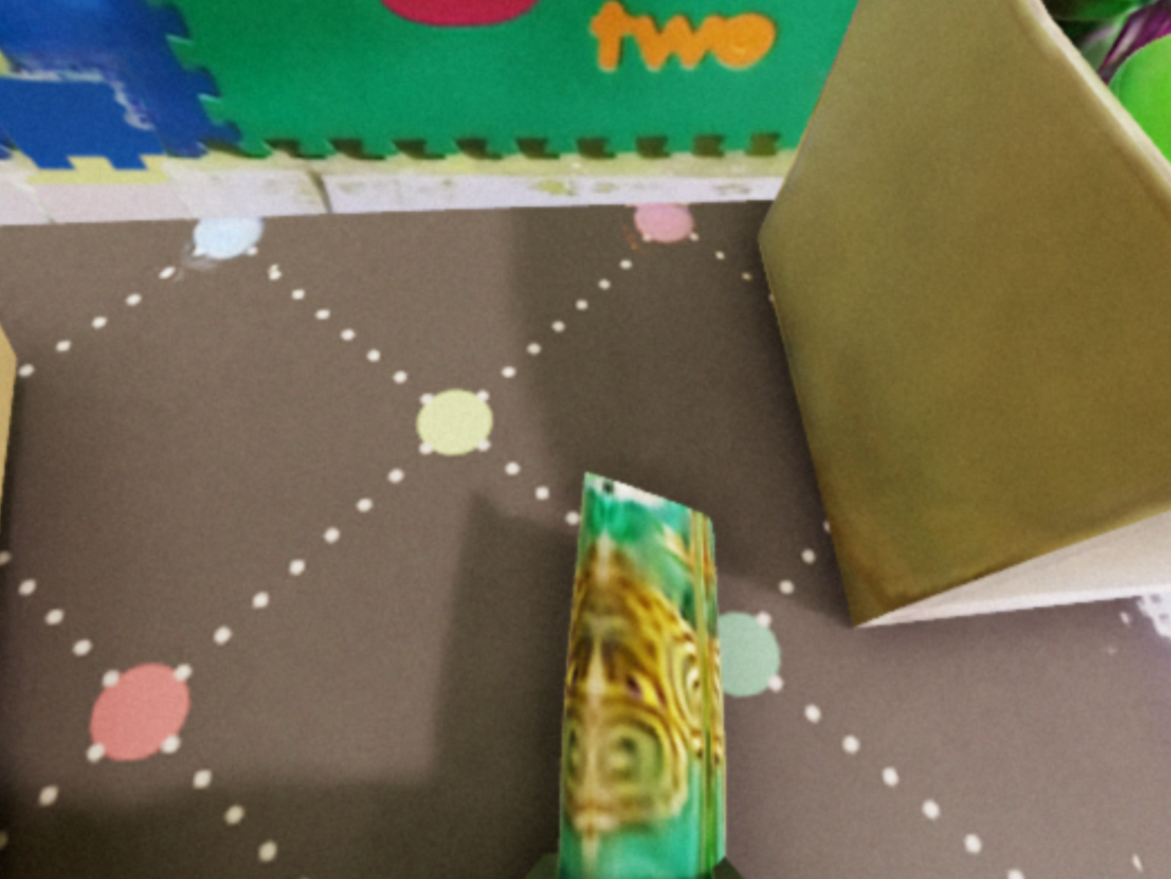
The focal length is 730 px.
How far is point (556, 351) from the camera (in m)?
0.152
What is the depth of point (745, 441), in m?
0.146
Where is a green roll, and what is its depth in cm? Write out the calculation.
Position in the image: (661, 585)
Edges: (564, 721), (723, 725)
Size in pixels = √((723 - 564)² + (725 - 721)²) = 159 px
Physical size ≈ 1.9 cm
Distance from the camera = focal length × physical size / size in pixels = 730 × 1.9 / 159 = 8.7 cm
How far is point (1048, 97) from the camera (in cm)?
7.0
